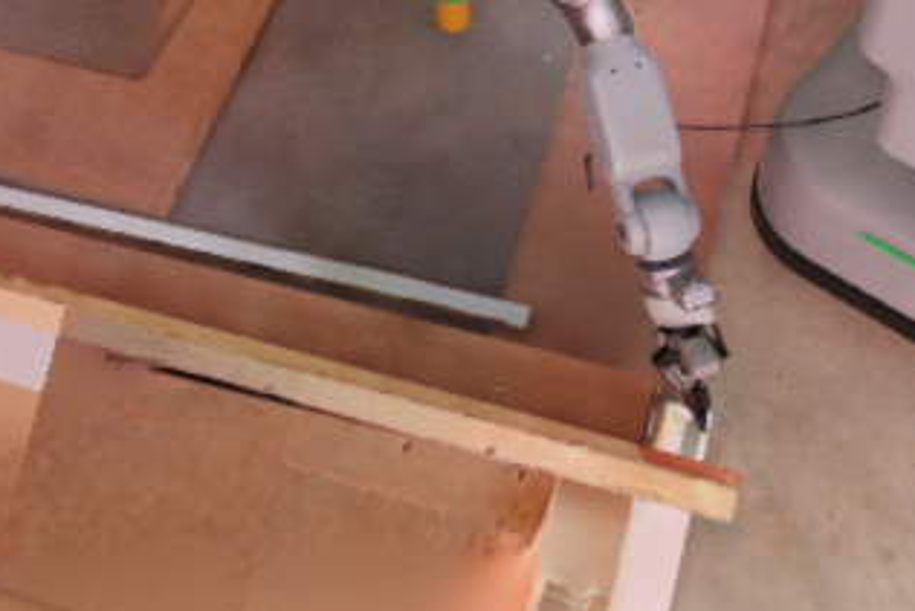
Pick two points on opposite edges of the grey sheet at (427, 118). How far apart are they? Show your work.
True size ≈ 55.0 cm
Endpoints: (237, 75), (546, 145)
Apparent size = √((546 − 237)² + (145 − 75)²) = 317 px
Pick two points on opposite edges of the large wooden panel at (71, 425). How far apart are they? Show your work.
True size ≈ 38.5 cm
Endpoints: (26, 596), (102, 313)
Apparent size = √((102 − 26)² + (596 − 313)²) = 293 px
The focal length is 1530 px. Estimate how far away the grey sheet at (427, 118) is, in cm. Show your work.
Depth = focal length × true size ÷ apparent size = 1530 × 55.0 ÷ 317 = 265.5 cm
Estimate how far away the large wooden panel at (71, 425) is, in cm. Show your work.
Depth = focal length × true size ÷ apparent size = 1530 × 38.5 ÷ 293 = 201.0 cm
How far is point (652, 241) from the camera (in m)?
1.94
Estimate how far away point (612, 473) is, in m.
1.84
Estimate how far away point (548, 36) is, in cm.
265.0
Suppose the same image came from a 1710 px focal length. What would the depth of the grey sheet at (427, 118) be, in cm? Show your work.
Depth = focal length × true size ÷ apparent size = 1710 × 55.0 ÷ 317 = 296.7 cm
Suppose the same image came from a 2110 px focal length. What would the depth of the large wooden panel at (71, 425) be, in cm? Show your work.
Depth = focal length × true size ÷ apparent size = 2110 × 38.5 ÷ 293 = 277.3 cm
